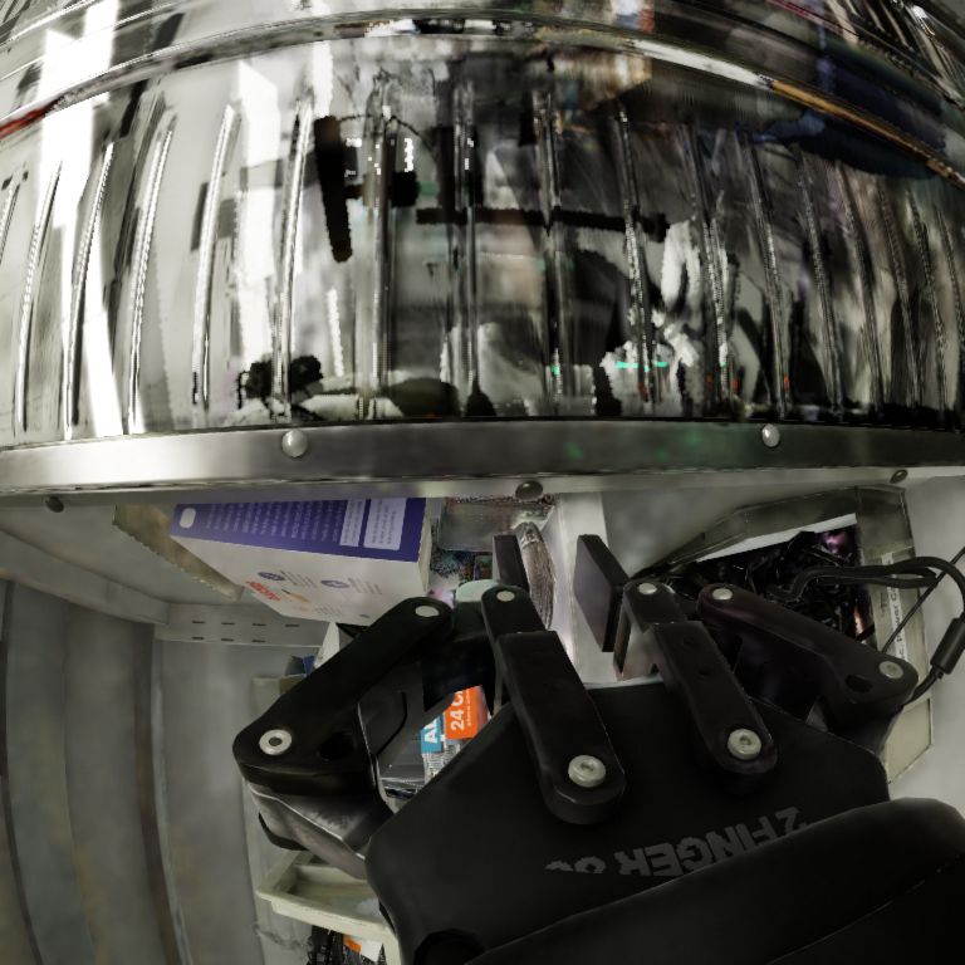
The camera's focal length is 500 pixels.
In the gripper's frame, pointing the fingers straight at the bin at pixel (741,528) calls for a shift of 0.151 meters to the right and 0.038 meters down.
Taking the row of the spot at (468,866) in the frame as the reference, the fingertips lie above it.
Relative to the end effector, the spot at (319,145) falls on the left.
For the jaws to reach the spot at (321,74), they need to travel 0.076 meters to the left, 0.175 meters up and 0.028 meters forward.
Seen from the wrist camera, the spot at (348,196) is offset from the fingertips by 0.061 meters to the left.
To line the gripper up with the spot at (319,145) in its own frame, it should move 0.073 meters to the left and 0.141 meters up.
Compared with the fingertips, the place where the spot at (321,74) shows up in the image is higher.
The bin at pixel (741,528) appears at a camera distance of 0.285 meters.
